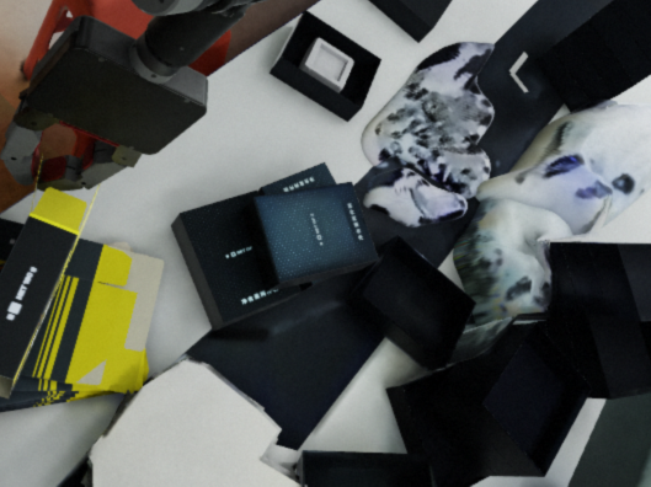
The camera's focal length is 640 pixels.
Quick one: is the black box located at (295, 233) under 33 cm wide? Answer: yes
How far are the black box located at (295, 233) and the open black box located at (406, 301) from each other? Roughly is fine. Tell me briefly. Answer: About 27 cm, straight-line.
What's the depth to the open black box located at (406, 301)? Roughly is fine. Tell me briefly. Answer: Approximately 107 cm.
